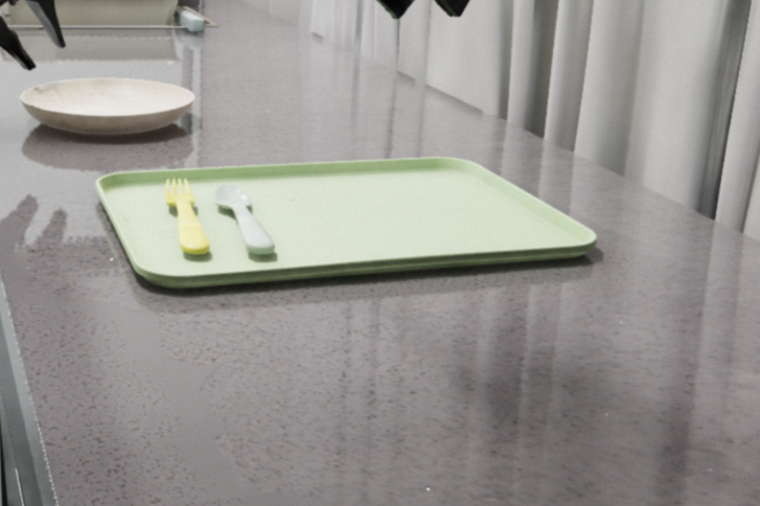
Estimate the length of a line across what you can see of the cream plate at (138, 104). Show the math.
True size ~ 18.1 cm
Edges: (24, 106), (191, 106)
Size in the image = 191 - 24 = 167 px
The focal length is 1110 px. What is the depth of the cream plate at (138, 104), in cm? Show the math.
Depth = focal length * true size / size in the image = 1110 * 18.1 / 167 = 120.3 cm
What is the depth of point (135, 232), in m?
0.904
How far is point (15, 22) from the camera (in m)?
1.895
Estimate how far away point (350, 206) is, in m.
0.988
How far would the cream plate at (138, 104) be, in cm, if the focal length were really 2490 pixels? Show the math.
Depth = focal length * true size / size in the image = 2490 * 18.1 / 167 = 269.9 cm
